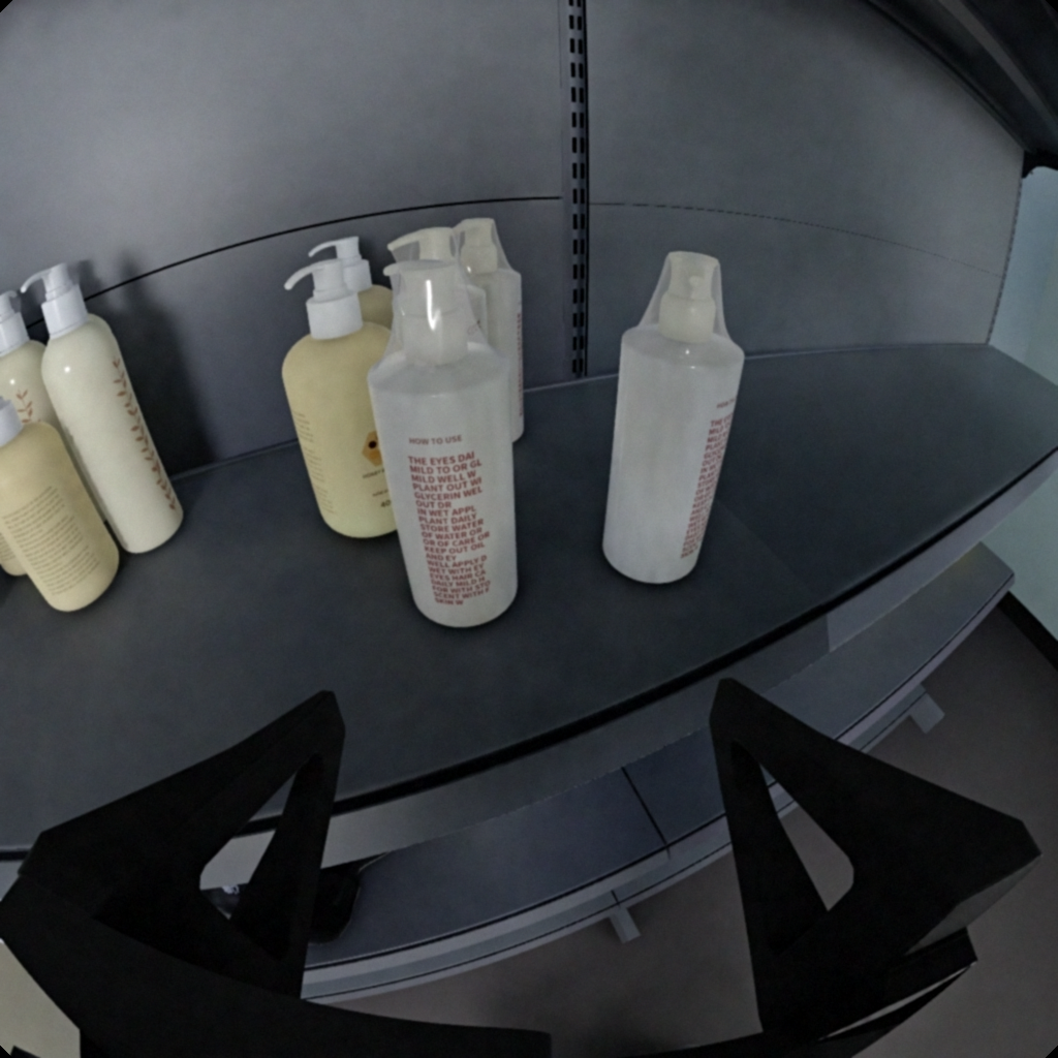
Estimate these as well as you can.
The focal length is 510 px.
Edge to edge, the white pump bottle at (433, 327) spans 56 mm.
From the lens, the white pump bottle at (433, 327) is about 173 mm away.
